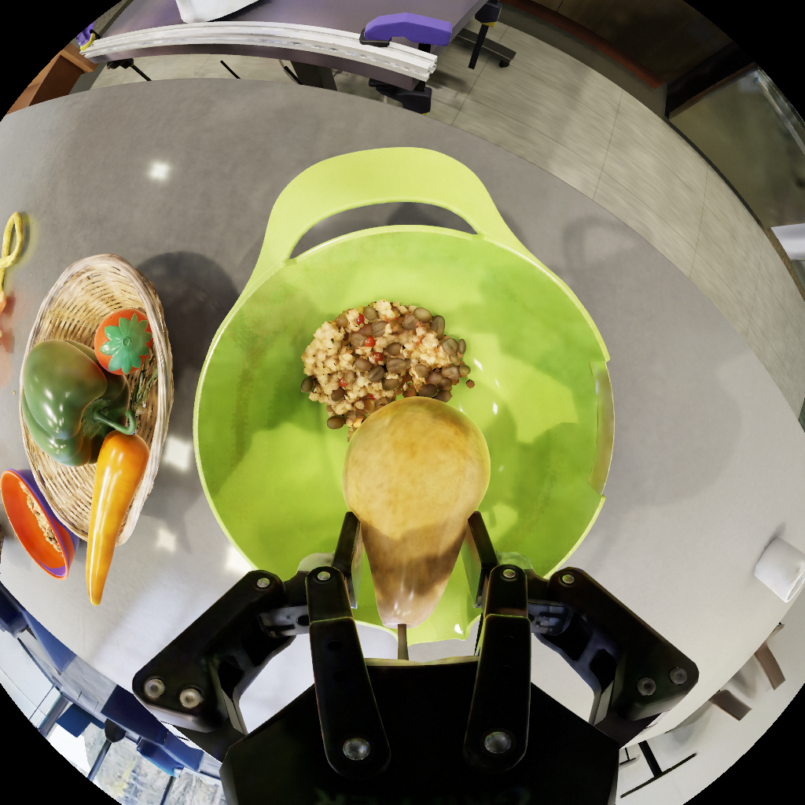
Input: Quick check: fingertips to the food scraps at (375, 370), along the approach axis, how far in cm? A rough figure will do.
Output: 6 centimetres
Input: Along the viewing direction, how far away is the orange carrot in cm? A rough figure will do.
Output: 16 centimetres
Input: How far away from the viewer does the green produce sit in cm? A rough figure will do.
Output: 13 centimetres
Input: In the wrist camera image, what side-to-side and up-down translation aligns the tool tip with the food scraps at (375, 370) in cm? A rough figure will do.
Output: Left 2 centimetres, then up 6 centimetres
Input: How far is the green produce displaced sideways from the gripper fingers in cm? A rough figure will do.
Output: Left 20 centimetres
